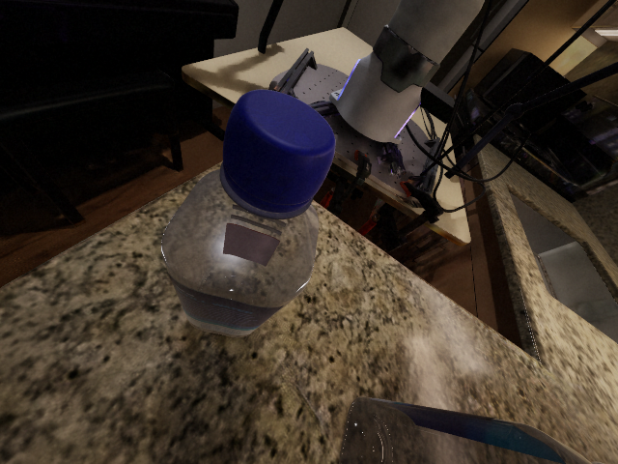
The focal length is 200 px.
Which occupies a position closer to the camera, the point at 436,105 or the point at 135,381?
the point at 135,381

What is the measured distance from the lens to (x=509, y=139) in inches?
38.47

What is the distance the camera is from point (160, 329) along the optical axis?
0.161m

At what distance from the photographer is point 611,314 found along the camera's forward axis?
1.995ft

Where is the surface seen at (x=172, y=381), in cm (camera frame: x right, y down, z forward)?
(-10.0, 10.9, 14.9)

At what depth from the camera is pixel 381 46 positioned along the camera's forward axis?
338 mm

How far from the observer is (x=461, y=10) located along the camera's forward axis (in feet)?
0.915

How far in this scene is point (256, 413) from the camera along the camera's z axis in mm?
157

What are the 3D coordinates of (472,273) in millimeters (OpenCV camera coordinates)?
(449, 113, 559)

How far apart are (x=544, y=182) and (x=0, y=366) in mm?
1671

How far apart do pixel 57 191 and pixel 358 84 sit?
3.618 ft

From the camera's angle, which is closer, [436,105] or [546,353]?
[546,353]

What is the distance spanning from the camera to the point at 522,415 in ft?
0.823

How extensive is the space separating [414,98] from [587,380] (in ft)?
1.840

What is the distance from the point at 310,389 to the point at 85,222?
1.262 meters

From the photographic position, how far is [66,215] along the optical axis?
32.68 inches

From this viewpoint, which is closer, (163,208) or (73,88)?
(163,208)

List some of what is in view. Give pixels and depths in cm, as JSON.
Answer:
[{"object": "bench", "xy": [98, 72], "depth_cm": 73.9}, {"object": "empty water bottle", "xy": [238, 246], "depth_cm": 6.8}]
